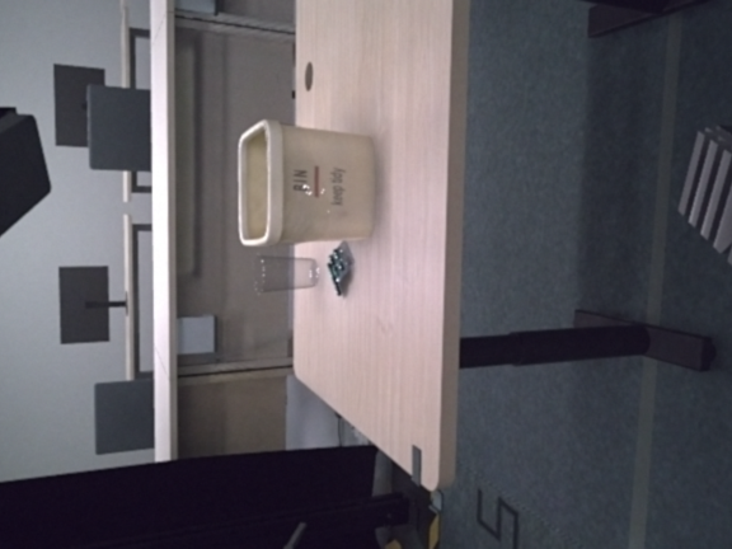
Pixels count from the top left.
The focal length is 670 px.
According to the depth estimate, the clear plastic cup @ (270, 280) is 110.5 cm from the camera.
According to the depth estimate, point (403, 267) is 82.3 cm from the camera.
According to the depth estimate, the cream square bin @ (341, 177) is 88.2 cm from the camera.
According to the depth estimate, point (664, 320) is 122.0 cm from the camera.
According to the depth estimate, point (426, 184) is 76.1 cm from the camera.
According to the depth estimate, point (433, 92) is 74.0 cm from the camera.
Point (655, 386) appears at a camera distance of 124.2 cm.
